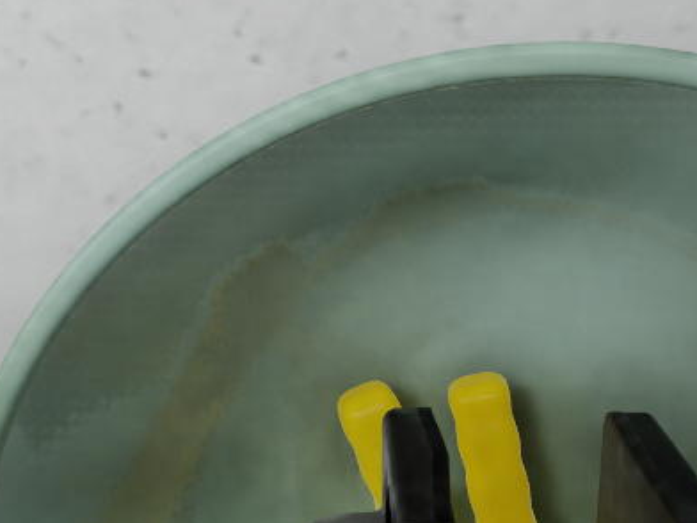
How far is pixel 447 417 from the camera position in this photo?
0.795 feet

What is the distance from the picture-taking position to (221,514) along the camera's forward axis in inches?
9.10

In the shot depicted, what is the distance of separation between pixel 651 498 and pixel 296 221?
82 mm

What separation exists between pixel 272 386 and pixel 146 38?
0.240ft

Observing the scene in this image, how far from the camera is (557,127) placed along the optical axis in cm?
18.9

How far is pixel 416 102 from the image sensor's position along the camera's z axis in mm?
158

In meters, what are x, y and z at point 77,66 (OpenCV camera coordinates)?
(-0.055, -0.039, 0.236)

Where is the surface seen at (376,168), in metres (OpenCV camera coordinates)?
(0.005, -0.016, 0.199)

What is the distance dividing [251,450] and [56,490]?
0.180ft

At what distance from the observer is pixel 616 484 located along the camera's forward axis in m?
0.163

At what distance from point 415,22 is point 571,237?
5.1 cm

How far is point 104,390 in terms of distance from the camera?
0.190m

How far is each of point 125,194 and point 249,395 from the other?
4.9 cm

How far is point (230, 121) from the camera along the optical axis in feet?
0.777

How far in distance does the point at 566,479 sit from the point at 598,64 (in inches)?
4.80

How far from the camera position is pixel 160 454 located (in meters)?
0.216

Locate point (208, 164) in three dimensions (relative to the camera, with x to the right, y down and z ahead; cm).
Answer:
(-1.8, -1.2, 14.9)

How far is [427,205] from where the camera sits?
0.715ft
